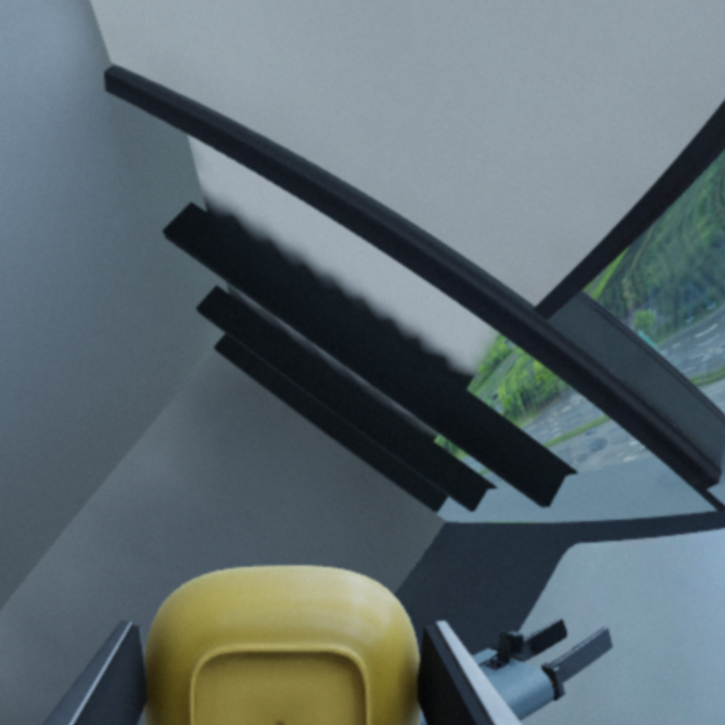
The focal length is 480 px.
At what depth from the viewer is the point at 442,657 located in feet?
0.378

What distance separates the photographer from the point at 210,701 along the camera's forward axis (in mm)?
106

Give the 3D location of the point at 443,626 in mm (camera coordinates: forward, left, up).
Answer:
(131, -27, -79)

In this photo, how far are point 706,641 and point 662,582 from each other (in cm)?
15.9

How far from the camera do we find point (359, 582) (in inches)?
5.78

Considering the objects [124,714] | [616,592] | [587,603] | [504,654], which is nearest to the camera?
[124,714]

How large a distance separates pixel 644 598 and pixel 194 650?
73.9 centimetres

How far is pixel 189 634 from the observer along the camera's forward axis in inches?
4.55

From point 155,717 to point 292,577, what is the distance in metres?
0.063

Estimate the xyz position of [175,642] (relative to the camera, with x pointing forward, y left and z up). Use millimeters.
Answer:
(115, 50, -81)

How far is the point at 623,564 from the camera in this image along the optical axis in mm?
708

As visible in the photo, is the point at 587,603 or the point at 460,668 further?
the point at 587,603

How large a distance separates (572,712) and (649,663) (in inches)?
5.46

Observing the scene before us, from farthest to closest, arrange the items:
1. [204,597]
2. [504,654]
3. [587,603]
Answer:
[587,603], [504,654], [204,597]

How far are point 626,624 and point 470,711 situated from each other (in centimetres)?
70.6

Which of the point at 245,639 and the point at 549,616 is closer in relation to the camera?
the point at 245,639

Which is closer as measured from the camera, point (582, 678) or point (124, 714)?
point (124, 714)

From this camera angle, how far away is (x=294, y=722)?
10.7 cm

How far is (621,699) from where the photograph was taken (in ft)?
1.580

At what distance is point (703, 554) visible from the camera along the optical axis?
1.775 feet

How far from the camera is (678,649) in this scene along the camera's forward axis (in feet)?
1.515

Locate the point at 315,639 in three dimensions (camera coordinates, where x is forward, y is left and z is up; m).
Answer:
(0.119, 0.010, -0.077)

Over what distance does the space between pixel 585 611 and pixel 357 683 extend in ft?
2.596
